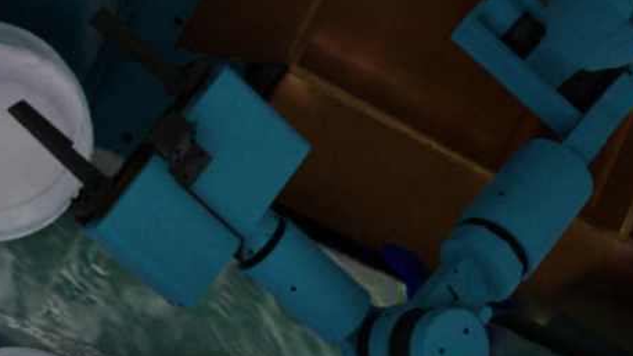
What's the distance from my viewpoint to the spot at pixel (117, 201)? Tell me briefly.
About 62.2 cm.
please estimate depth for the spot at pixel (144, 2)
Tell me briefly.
About 141.2 cm.
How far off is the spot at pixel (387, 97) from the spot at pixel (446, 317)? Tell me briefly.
The distance is about 114.8 cm.
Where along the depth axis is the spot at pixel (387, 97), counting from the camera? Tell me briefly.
177.7 cm or so.
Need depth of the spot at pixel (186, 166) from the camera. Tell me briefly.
Depth: 63.9 cm.
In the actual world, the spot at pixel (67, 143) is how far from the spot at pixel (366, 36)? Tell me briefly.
Roughly 121.7 cm in a straight line.
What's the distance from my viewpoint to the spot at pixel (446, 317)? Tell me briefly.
Around 65.5 cm.
